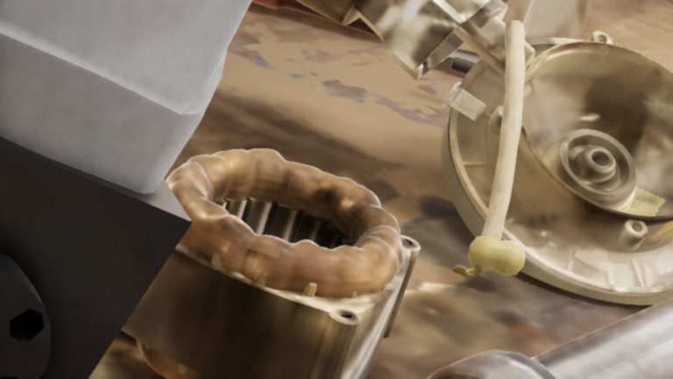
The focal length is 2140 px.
Operator: How much further away from here is the spot at (626, 280) than the spot at (489, 361)?
Options: 8.5 centimetres | 18.6 centimetres
Robot: 18.6 centimetres
Operator: How much further away from here is the spot at (623, 112) than the spot at (357, 277)?
Options: 22.0 centimetres | 10.8 centimetres
Robot: 22.0 centimetres
Operator: How much further away from here is the spot at (283, 353) than the spot at (147, 52)?
Options: 13.5 centimetres | 7.2 centimetres | 3.8 centimetres | 25.3 centimetres
Robot: 25.3 centimetres
Operator: Estimate, in the real 3D scene, the distance from the spot at (623, 112) to the spot at (626, 280).
Options: 8.3 centimetres | 5.9 centimetres
Robot: 8.3 centimetres
